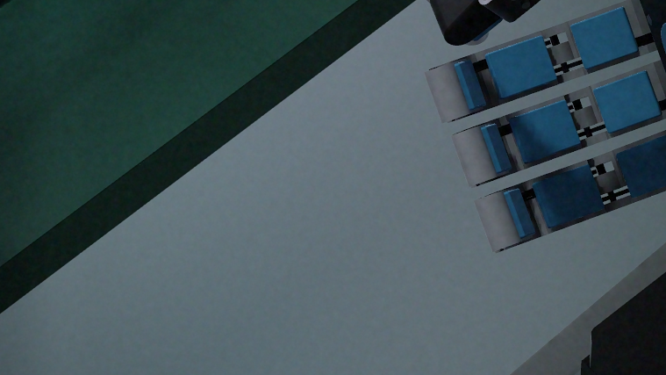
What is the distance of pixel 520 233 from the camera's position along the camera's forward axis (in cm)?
108.8

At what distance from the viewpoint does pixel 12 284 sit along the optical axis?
3.346 ft

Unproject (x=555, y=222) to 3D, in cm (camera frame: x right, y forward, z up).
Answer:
(10.2, 111.6, -1.6)

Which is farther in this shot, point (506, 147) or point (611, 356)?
point (506, 147)

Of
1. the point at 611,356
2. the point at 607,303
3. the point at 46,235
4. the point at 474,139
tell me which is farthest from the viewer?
the point at 607,303

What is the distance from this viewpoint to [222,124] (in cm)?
106.1

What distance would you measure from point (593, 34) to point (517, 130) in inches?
2.28

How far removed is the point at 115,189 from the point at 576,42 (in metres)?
0.236

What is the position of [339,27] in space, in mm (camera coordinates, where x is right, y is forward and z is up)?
(3, 1082, 71)

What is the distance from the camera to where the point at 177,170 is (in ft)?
3.472

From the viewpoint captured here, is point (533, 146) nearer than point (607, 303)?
Yes

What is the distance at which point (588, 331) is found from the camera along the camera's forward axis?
1631mm

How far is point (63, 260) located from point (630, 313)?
2.125 ft

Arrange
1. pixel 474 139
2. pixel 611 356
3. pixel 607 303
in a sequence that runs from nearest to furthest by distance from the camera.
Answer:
pixel 611 356 < pixel 474 139 < pixel 607 303

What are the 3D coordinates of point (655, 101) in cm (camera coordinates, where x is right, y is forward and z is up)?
(14.7, 111.7, 3.9)

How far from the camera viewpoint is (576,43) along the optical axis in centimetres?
112.9

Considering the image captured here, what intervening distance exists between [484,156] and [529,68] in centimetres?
6.2

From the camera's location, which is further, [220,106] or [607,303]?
[607,303]

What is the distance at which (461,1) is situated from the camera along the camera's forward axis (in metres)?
1.032

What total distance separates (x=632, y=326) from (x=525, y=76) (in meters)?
0.718

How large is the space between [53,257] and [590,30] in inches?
10.83

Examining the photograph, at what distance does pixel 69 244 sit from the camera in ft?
3.388

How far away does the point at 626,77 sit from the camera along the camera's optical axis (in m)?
1.121
